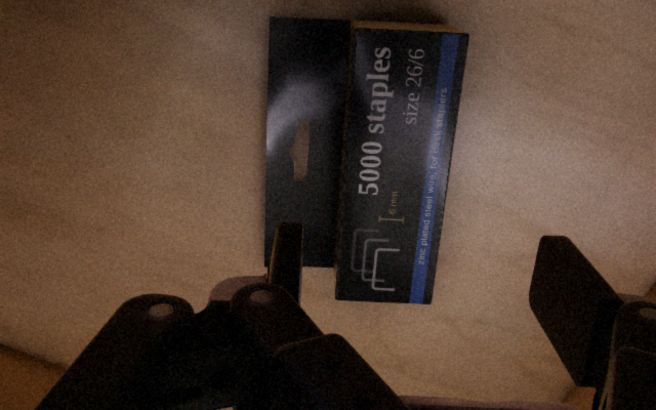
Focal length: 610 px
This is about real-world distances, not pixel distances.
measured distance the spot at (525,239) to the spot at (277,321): 192 mm
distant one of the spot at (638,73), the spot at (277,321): The spot at (638,73)
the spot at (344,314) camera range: 289 mm
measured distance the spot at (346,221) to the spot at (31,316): 164 mm
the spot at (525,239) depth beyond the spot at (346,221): 38 mm
